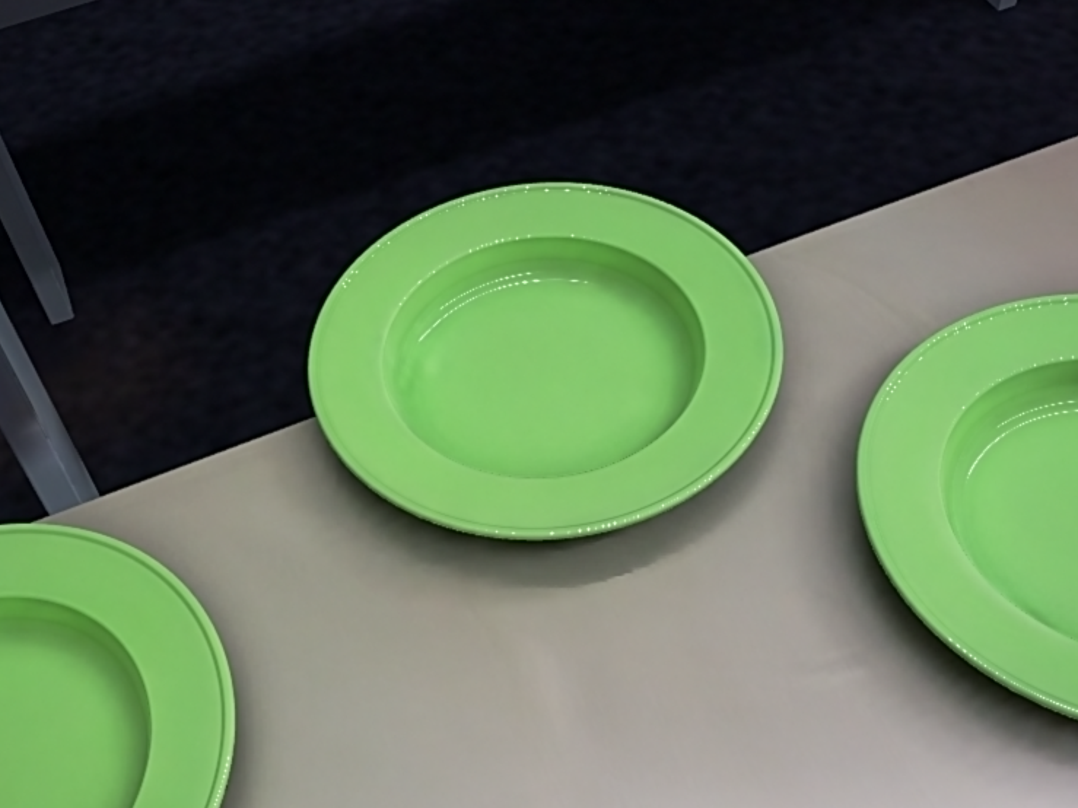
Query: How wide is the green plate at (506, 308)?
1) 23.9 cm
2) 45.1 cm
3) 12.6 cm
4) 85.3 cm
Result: 3
